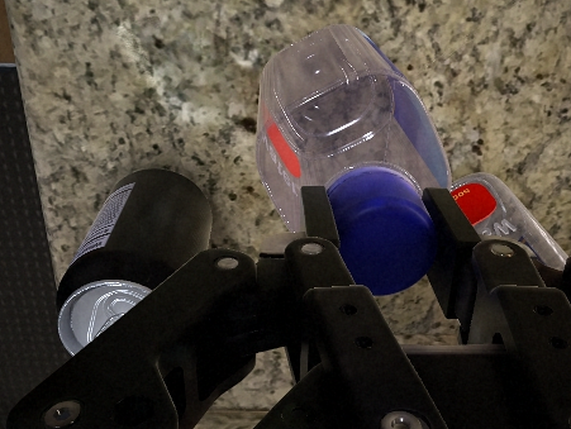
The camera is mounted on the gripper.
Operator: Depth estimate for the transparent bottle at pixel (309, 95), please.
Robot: 194 millimetres
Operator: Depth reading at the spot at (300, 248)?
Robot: 126 millimetres
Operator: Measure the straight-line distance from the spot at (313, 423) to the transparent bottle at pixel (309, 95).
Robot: 130 millimetres
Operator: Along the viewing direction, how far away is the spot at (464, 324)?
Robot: 135 millimetres
